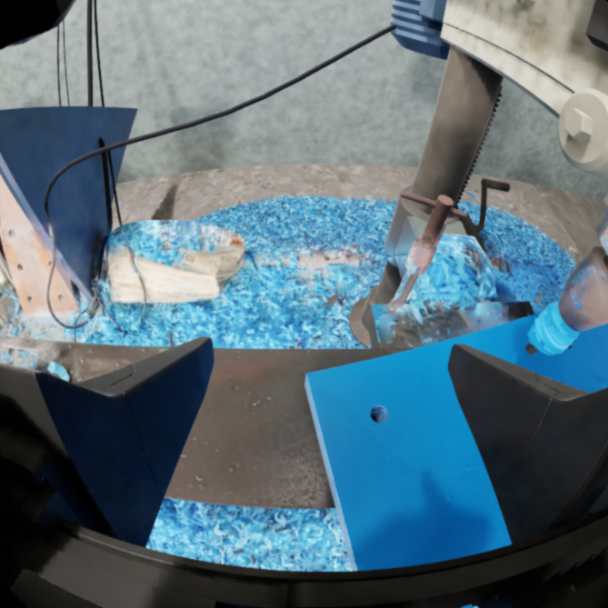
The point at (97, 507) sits 46 mm from the camera.
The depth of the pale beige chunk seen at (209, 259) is 936 mm.
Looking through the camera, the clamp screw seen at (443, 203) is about 284 mm away.
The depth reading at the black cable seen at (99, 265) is 912 mm.
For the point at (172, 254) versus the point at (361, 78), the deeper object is the point at (361, 78).
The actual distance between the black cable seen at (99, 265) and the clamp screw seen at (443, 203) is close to 1027 mm.
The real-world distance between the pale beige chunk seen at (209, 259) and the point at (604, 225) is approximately 930 mm.
